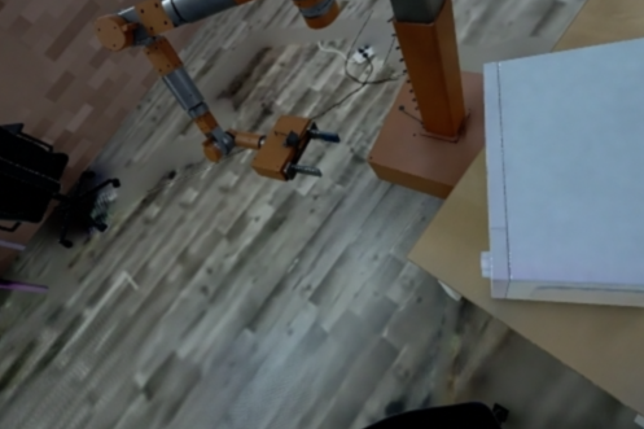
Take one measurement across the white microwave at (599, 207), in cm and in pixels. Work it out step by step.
Real span ≈ 48.8 cm
Endpoints: (573, 49), (615, 304)
Span in the image = √((615 - 573)² + (304 - 49)²) = 258 px
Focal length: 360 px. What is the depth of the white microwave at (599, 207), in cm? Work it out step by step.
Distance = focal length × real span / span in the image = 360 × 48.8 / 258 = 68.1 cm
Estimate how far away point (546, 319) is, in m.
0.801
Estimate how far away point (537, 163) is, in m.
0.667
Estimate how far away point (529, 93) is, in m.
0.720
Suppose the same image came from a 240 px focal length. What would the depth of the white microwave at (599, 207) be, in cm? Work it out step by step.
Distance = focal length × real span / span in the image = 240 × 48.8 / 258 = 45.4 cm
